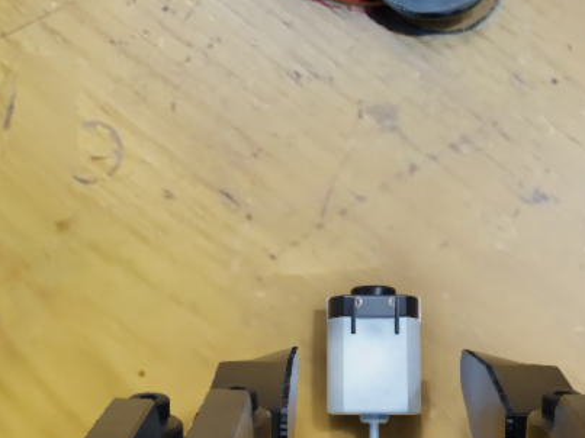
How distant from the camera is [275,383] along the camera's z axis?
186 millimetres

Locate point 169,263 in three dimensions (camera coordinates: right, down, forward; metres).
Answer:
(-0.028, 0.010, 0.257)

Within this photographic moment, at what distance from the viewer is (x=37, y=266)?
0.26m

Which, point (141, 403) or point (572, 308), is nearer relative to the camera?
point (141, 403)

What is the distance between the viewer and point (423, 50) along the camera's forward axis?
10.43 inches

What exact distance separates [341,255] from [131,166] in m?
0.05

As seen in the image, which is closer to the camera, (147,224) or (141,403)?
(141,403)

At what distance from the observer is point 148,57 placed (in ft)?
0.87

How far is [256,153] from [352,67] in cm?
3.0

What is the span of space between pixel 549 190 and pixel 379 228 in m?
0.04

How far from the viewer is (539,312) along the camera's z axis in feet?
0.83

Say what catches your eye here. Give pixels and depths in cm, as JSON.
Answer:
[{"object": "small silver motor", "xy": [388, 324], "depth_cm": 23.8}]

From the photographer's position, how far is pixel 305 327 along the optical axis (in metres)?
0.25

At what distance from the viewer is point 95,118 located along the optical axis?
0.26 metres

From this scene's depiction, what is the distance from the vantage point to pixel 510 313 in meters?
0.25

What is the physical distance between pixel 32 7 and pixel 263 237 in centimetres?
7.8

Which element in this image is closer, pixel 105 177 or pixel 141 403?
pixel 141 403

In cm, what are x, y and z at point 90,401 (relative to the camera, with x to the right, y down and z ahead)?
(-4.5, 4.1, 25.2)
